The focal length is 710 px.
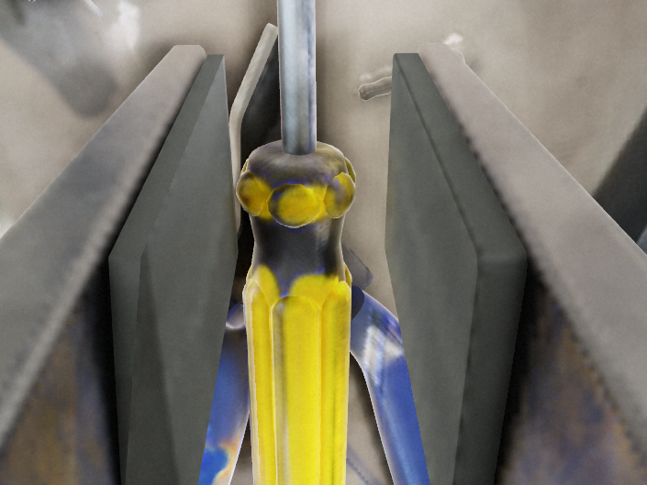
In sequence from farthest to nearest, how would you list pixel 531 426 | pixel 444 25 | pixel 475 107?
pixel 444 25
pixel 475 107
pixel 531 426

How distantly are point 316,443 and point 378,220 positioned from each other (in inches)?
1.57

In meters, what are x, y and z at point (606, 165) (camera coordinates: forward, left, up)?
(0.148, -0.059, 0.016)

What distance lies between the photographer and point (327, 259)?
3.95 inches

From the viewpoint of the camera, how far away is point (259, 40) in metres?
0.102

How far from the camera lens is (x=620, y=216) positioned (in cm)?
15.8

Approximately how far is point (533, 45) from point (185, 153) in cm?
8.6

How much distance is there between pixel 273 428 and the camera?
114mm

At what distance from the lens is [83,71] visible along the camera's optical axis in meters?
0.093

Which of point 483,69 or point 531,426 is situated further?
point 483,69

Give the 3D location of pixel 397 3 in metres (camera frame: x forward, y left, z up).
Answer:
(0.110, -0.011, 0.037)

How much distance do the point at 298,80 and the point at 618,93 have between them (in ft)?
0.261

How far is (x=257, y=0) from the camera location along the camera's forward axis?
99 millimetres

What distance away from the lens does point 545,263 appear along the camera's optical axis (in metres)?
0.042

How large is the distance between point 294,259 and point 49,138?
0.119ft

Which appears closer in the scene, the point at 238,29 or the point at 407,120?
the point at 407,120

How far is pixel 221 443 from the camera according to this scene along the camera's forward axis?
118 mm
